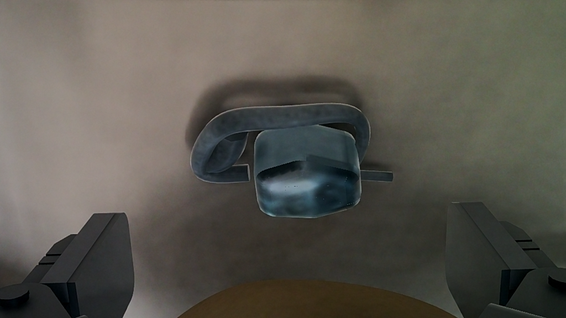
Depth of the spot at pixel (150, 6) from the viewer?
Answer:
6.8 inches.
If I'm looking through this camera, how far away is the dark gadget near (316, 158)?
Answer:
7.5 inches.
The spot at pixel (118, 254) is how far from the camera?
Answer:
5.5 inches.
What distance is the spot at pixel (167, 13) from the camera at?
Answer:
6.8 inches.
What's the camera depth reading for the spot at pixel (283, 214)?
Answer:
8.1 inches.
